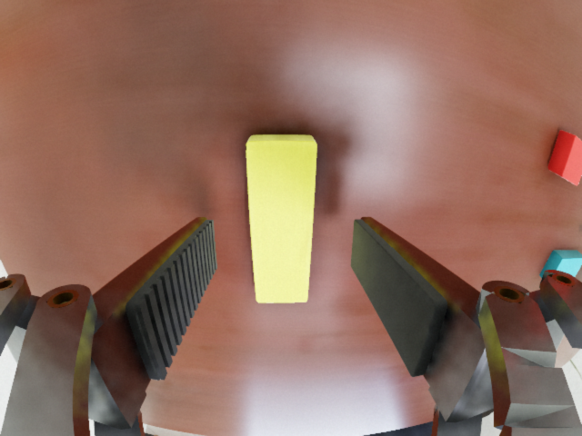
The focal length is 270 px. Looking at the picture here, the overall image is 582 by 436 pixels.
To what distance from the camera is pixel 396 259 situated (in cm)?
6.5

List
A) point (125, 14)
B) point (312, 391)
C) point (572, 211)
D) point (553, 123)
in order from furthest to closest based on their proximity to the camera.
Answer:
point (312, 391)
point (572, 211)
point (553, 123)
point (125, 14)

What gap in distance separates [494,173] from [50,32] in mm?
258

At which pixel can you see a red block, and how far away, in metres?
(571, 163), 0.108 metres

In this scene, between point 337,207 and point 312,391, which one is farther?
point 312,391

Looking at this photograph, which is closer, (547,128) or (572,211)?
(547,128)

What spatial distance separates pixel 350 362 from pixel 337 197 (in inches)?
6.03

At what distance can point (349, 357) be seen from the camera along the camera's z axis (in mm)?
200

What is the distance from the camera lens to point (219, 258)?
0.147 m

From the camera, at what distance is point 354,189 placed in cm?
13.0

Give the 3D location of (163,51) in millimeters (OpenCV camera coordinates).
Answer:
(-56, -73, 95)

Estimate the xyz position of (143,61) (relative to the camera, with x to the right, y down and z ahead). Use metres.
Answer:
(-0.066, -0.070, 0.096)

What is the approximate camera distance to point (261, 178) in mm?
112

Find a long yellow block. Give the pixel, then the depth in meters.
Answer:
[267, 165], 0.110 meters

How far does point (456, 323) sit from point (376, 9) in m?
0.119

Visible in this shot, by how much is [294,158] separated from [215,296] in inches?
4.01

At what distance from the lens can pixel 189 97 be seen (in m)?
0.106

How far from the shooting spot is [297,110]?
112 millimetres

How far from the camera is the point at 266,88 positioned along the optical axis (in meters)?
0.107
